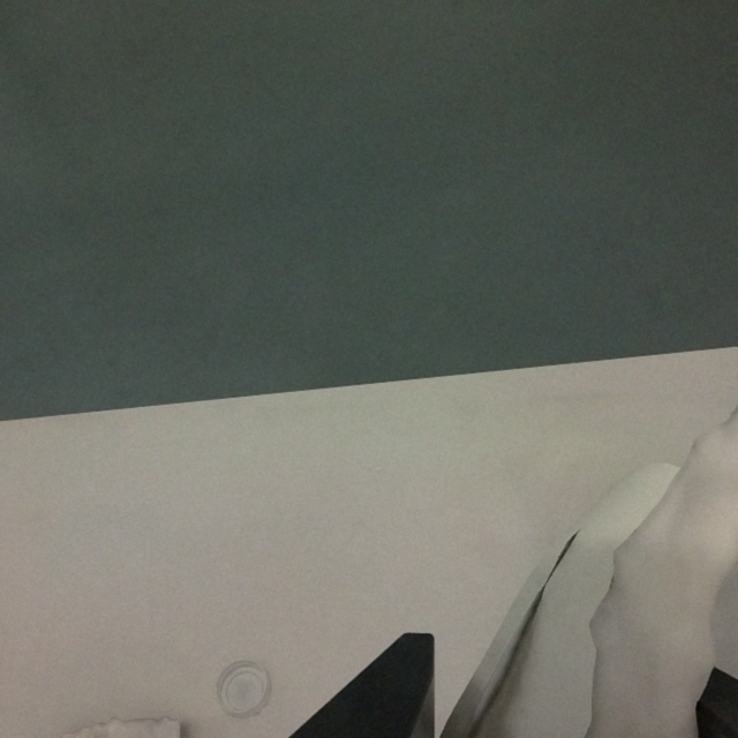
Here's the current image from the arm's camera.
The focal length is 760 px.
Depth-wise, along the approach, the clear bottle cap located at 240,687 lies in front of the fingers by 305 mm.
The end effector points straight at the clear bottle cap located at 240,687 after shifting 122 mm left and 193 mm down.
